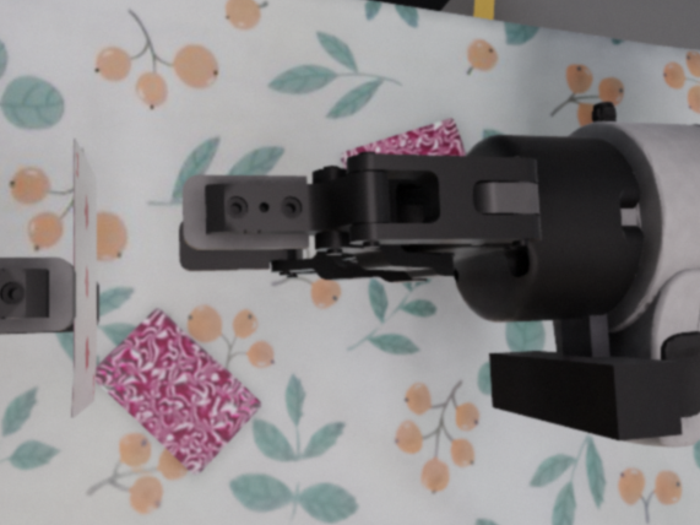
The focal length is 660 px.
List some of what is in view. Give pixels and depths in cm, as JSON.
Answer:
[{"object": "card", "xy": [86, 241], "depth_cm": 22.7}]

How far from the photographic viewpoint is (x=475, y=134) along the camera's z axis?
18.21 inches

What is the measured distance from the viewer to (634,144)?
25.0 centimetres

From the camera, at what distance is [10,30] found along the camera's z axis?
391 mm

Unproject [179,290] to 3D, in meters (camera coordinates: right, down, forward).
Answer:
(-0.104, 0.017, 0.401)

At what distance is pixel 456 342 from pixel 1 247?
11.35 inches

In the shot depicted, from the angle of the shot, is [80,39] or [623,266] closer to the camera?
[623,266]

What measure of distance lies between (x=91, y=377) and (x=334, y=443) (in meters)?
0.210

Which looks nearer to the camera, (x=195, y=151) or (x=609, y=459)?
(x=195, y=151)

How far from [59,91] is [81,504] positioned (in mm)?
244

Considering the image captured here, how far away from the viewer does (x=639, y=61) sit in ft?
1.653

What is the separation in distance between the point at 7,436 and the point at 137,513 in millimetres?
86

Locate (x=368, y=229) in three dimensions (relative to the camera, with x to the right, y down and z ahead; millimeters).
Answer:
(5, -9, 181)

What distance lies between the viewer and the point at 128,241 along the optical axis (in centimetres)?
39.6

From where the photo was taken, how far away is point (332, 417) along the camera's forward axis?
1.368ft

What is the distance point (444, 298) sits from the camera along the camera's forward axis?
1.458 feet

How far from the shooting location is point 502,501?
1.444 ft

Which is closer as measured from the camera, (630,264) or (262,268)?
(630,264)
